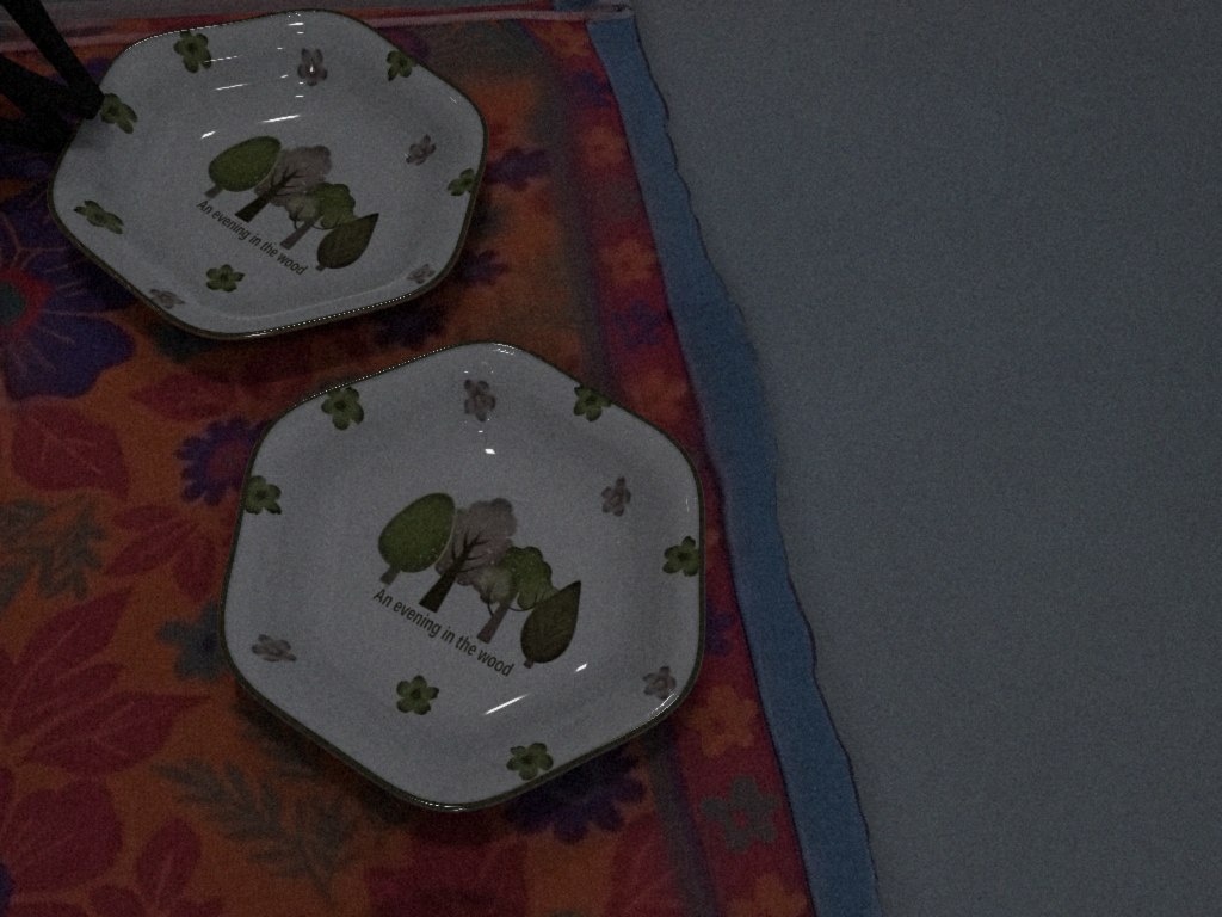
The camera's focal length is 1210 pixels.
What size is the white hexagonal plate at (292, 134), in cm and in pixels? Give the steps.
True size ≈ 20.2 cm
Edge pixels: (50, 212), (488, 137)
Size in the image = √((488 − 50)² + (212 − 137)²) = 444 px
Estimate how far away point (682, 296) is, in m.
0.601
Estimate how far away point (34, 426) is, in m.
0.526
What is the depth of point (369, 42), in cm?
61.0
